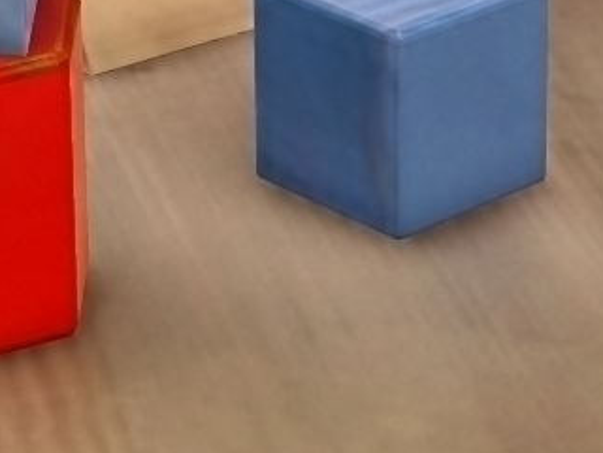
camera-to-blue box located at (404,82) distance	55 cm.
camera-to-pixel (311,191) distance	57 cm.
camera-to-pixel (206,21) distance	62 cm.
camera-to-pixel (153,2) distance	61 cm.
